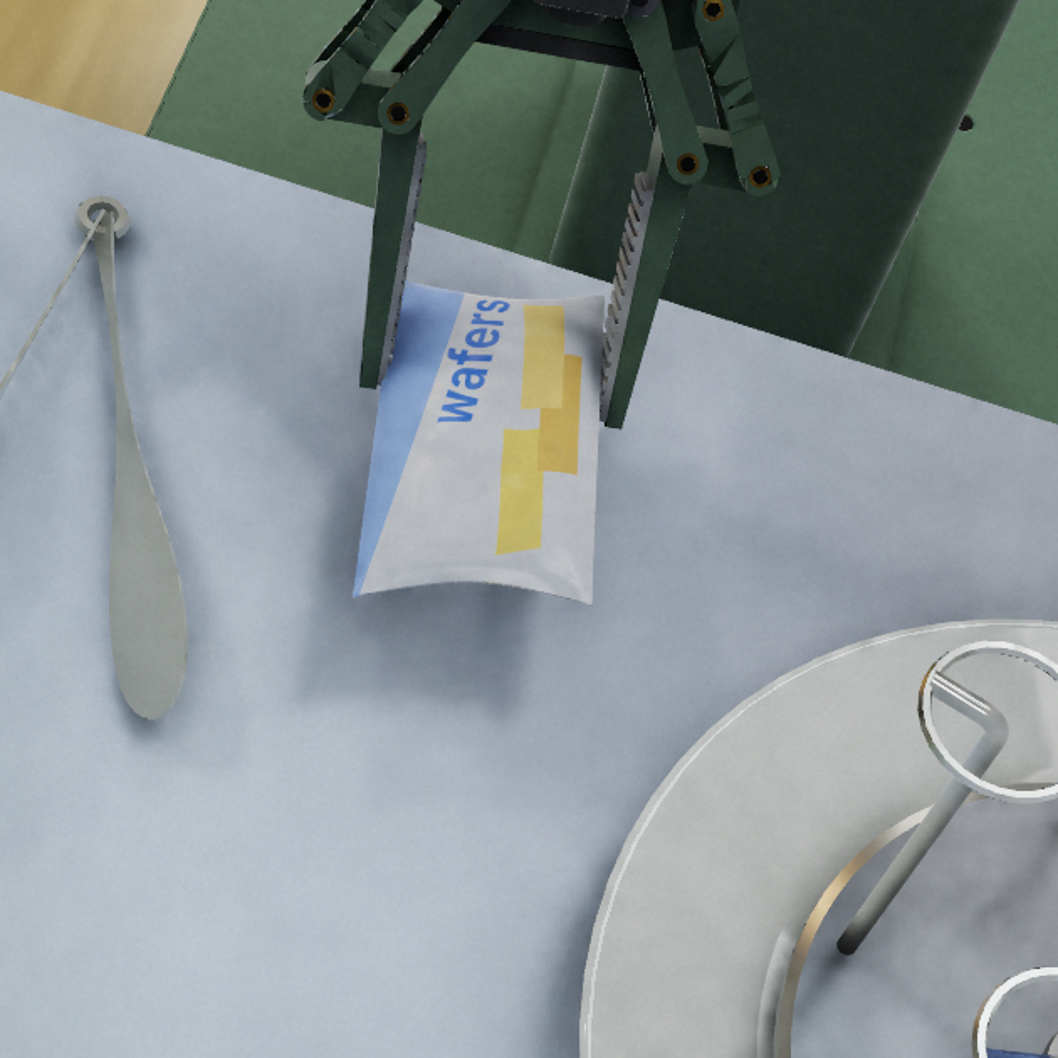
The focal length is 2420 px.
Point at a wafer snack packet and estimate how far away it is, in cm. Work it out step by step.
Position in the image: (499, 408)
Endpoints: (374, 438), (597, 448)
Apparent size = √((597 − 374)² + (448 − 438)²) = 223 px
Actual size ≈ 6.2 cm
Depth = focal length × actual size / apparent size = 2420 × 6.2 / 223 = 67.3 cm
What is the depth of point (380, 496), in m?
0.644
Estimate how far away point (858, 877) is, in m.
0.628
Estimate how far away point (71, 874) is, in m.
0.618
